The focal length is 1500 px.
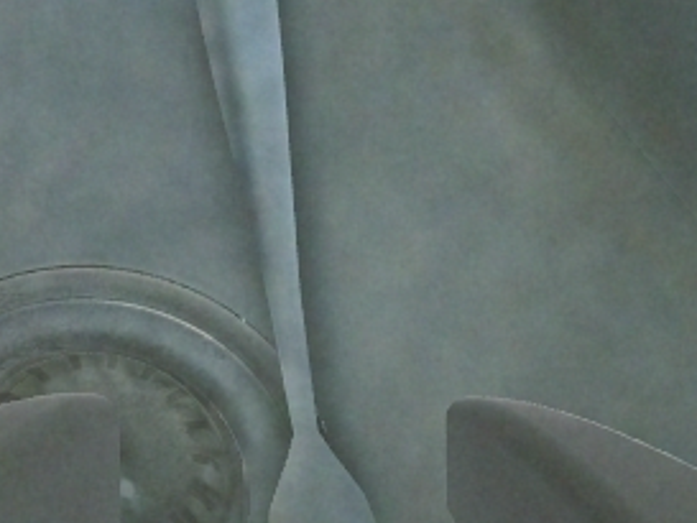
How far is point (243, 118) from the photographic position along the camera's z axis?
352 millimetres

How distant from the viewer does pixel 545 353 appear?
0.38 meters

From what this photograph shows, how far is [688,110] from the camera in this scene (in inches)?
12.98

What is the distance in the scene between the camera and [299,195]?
1.206 ft

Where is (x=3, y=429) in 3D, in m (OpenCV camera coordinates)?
(-0.027, 0.013, 0.119)

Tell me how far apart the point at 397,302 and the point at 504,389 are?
0.117ft

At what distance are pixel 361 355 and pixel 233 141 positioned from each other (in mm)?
67

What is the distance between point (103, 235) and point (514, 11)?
0.376ft

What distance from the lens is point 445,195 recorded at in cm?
36.8

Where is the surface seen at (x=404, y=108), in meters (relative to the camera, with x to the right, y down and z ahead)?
(0.014, -0.037, 0.360)

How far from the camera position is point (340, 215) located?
14.55 inches

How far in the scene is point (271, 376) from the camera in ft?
1.27

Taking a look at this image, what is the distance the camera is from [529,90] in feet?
1.16

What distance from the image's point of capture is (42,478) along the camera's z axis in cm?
11.9

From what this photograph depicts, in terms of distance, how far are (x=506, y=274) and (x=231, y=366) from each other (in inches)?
2.90

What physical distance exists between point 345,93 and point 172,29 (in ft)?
0.15

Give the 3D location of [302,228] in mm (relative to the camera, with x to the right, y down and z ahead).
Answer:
(-11, -8, 371)
